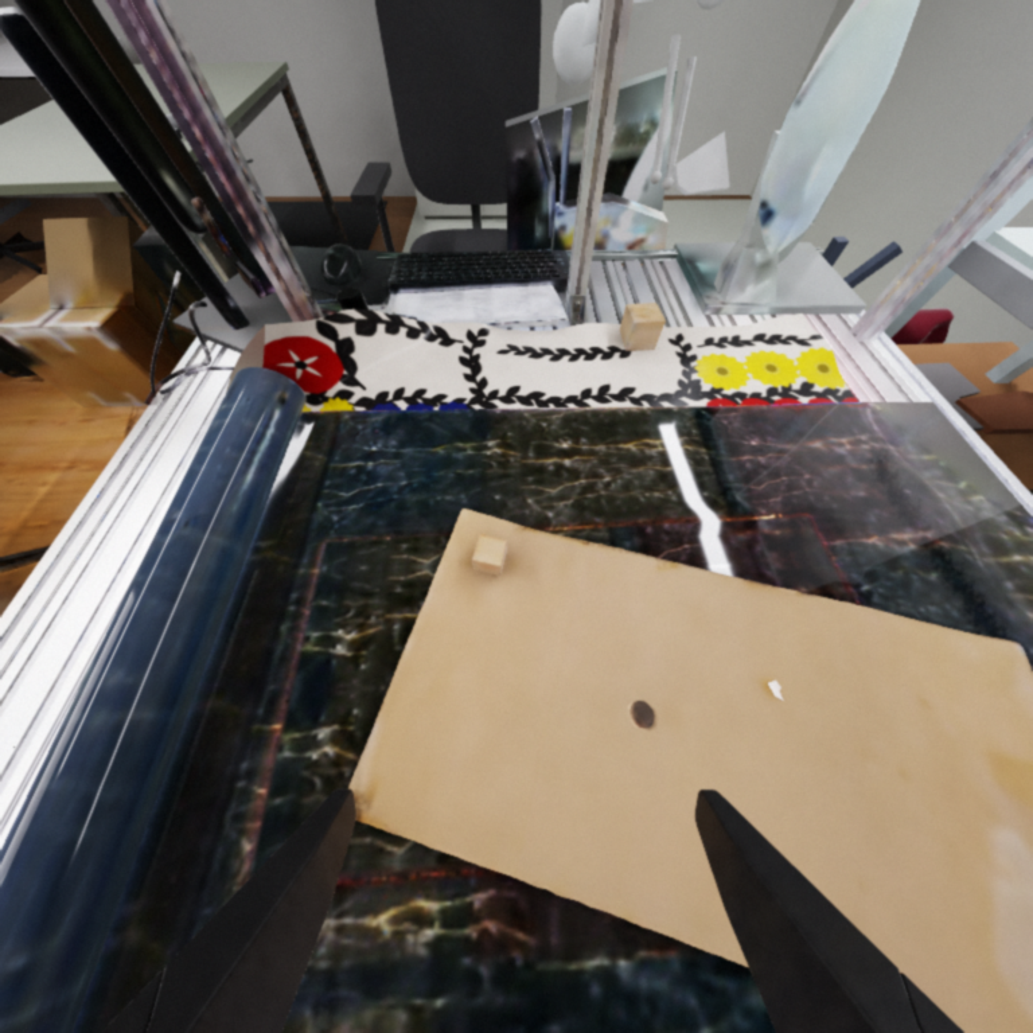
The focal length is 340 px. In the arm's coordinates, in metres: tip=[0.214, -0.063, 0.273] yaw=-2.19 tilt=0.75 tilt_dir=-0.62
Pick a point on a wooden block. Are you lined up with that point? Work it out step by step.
Wooden block: at (495, 550)
Spot straight below the gripper: (518, 735)
Gap right in the image ≈ -0.023 m
Gap up in the image ≈ 0.160 m
Image right, in the arm's axes = (cos(yaw), sin(yaw)) = (cos(-2.19), sin(-2.19)) = (-0.580, -0.814)
Image up, in the arm's axes = (-sin(yaw), cos(yaw)) = (0.814, -0.580)
Move = gap right * image right + gap up * image up = -0.023 * (-0.580, -0.814) + 0.160 * (0.814, -0.580) = (0.144, -0.074) m
Target = tip + move = (0.214, -0.063) + (0.144, -0.074) = (0.358, -0.137) m
Length of the move = sqrt(0.144^2 + (-0.074)^2) = 0.162 m
Lined up (within 0.02 m)? 0.162 >= 0.02, so no
